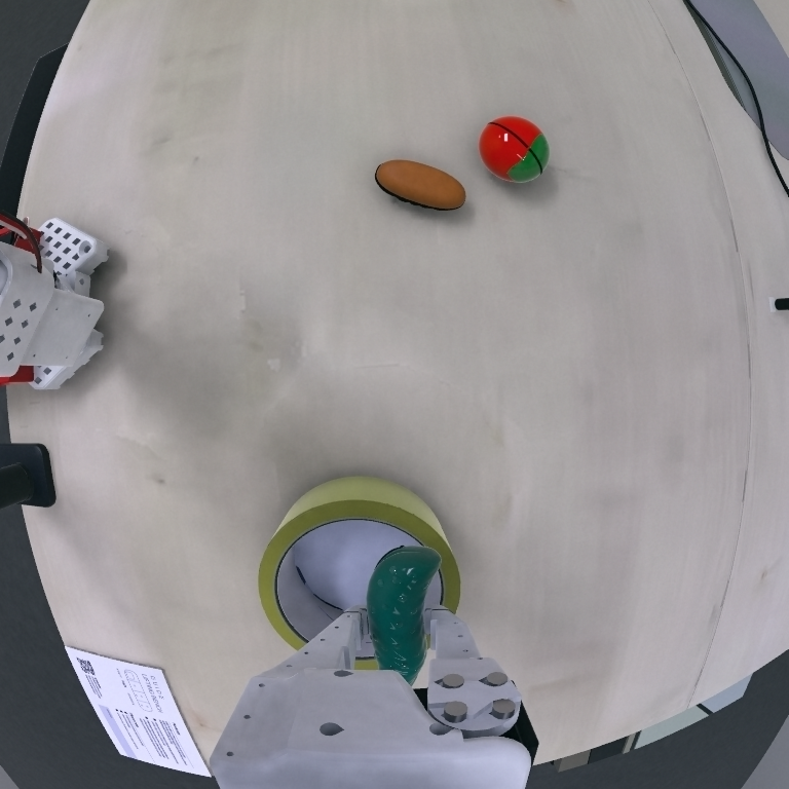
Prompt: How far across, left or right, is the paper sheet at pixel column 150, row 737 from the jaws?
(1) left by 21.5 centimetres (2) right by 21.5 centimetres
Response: 1

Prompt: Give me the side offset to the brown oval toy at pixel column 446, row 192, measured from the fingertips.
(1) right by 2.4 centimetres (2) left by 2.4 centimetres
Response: 1

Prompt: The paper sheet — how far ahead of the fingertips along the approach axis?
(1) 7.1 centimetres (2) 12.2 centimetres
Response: 1

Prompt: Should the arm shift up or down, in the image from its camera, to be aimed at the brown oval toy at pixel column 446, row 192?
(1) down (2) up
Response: 2

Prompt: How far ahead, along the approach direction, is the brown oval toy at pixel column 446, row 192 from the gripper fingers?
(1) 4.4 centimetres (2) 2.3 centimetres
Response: 1

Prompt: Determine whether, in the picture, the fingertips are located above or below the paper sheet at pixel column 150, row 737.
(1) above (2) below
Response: 1

